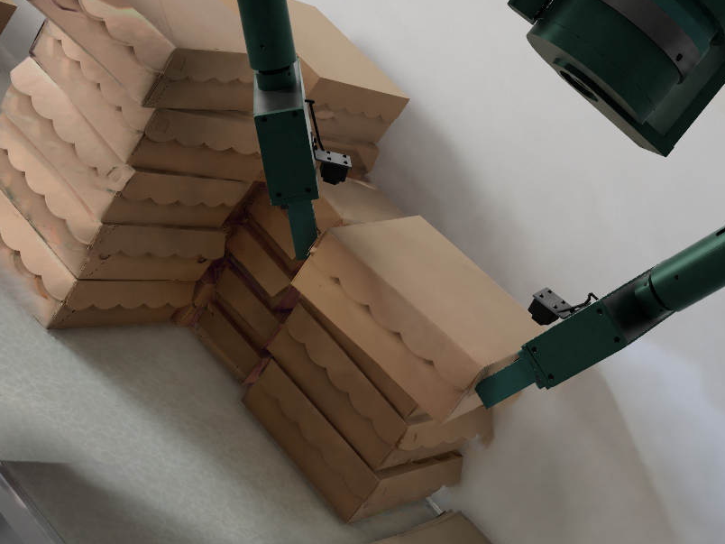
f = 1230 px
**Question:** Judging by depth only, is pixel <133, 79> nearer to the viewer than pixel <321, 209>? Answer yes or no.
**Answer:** yes

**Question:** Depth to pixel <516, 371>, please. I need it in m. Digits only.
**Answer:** 1.09

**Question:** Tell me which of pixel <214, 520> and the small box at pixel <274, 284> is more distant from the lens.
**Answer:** small box at pixel <274, 284>

